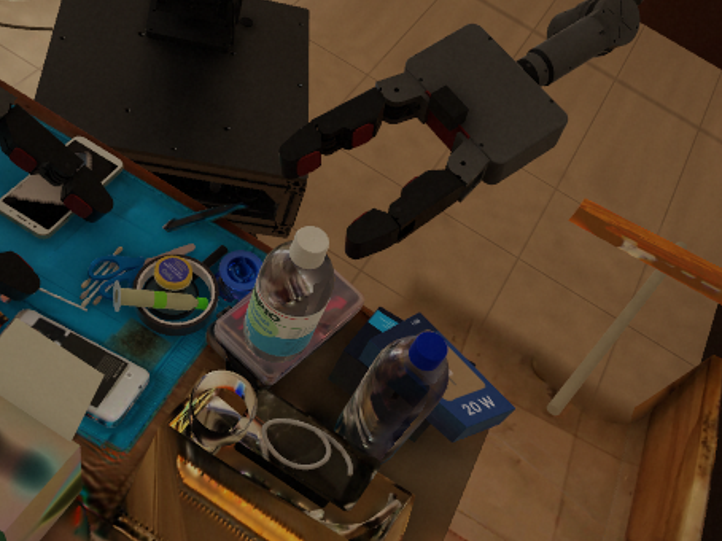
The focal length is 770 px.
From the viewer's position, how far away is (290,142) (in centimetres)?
87.0

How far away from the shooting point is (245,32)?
5.515 ft

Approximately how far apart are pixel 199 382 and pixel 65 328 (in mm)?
180

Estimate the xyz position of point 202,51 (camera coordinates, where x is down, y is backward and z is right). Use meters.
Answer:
(-0.447, -1.609, -0.326)

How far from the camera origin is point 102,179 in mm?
920

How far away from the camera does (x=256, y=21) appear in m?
1.713

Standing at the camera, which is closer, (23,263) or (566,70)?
(23,263)

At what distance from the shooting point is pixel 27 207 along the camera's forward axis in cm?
86.6

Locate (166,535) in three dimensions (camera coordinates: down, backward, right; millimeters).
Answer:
(251, -706, -185)

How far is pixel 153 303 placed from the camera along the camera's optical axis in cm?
81.4

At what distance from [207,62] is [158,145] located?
0.260m

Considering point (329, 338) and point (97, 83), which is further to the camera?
point (97, 83)

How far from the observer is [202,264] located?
0.864 metres

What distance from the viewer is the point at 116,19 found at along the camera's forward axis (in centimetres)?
159.0

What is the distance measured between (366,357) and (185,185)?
3.092 ft

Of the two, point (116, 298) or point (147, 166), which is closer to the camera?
point (116, 298)

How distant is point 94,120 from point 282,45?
0.467m
